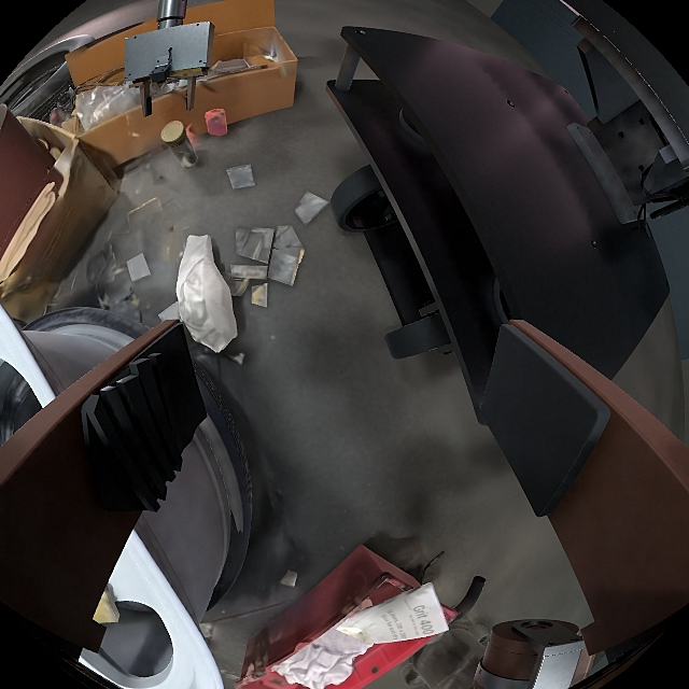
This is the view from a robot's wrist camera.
the black tyre at column 234, row 444 distance to camera: 37.6 cm
the white cloth at column 209, row 325 depth value: 39.9 cm
camera-nearest of the spot at column 394, row 144 and the printed paper sheet at column 374, row 624: The spot at column 394, row 144
